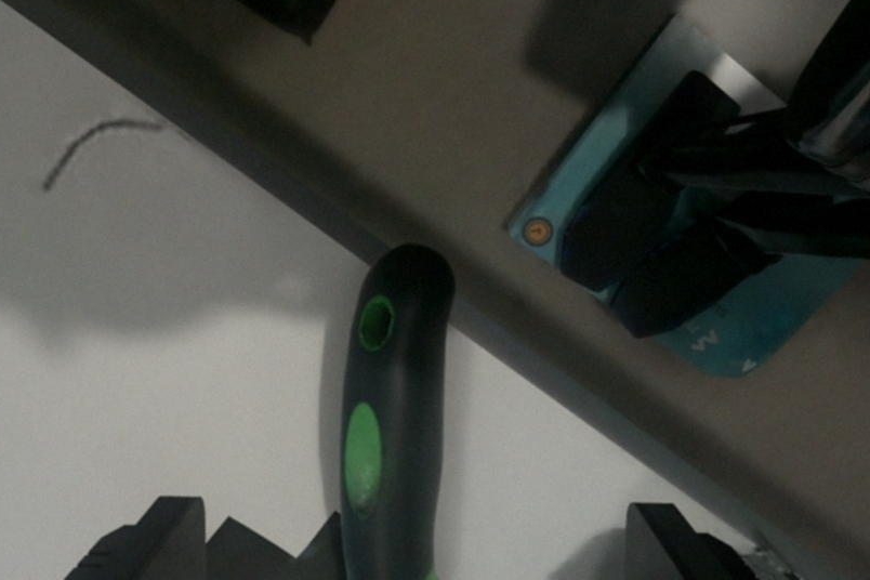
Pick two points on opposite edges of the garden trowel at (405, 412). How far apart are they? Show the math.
True size ~ 3.1 cm
Edge pixels: (340, 408), (444, 415)
Size in pixels = sqrt((444 - 340)**2 + (415 - 408)**2) = 104 px
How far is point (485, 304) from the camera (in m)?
1.06
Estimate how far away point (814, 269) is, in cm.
95.4
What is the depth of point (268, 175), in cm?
26.2
